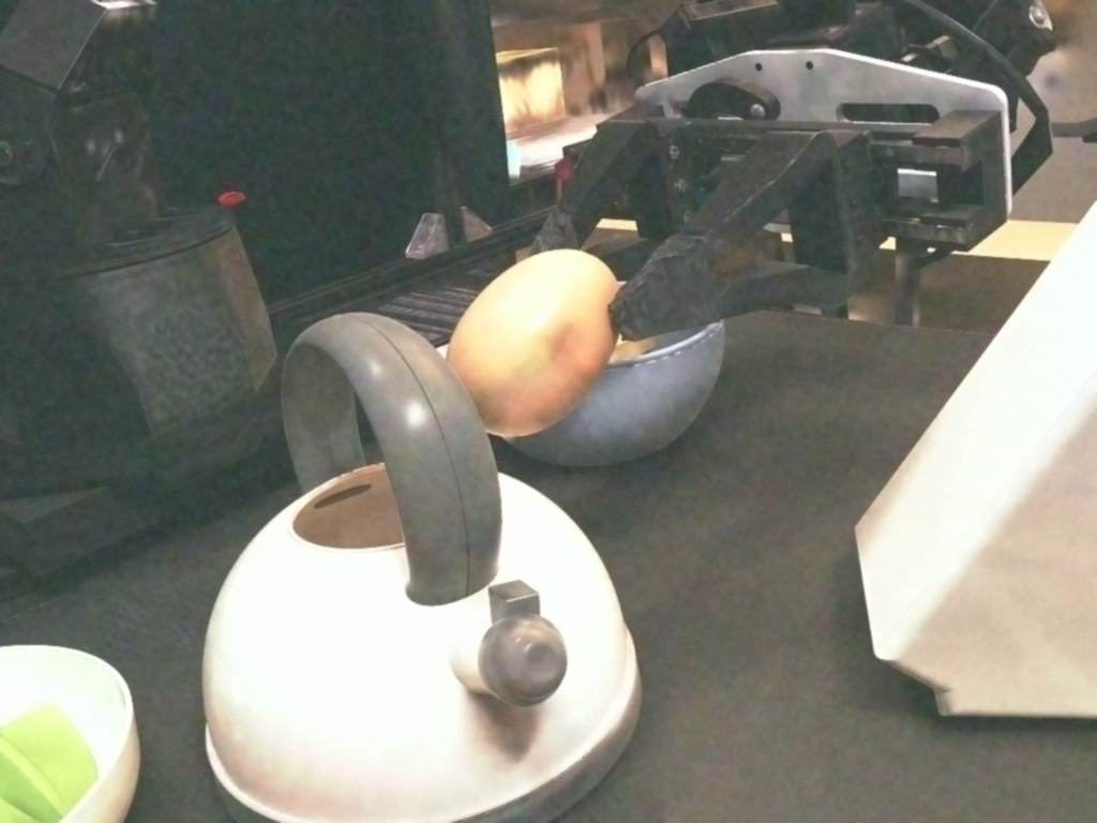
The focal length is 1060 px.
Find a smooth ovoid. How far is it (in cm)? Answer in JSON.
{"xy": [516, 390], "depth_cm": 28.9}
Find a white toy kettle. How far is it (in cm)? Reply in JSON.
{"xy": [467, 658], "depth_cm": 24.7}
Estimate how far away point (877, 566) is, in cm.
30.7
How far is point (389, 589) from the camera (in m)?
0.26
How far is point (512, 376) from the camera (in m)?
0.29
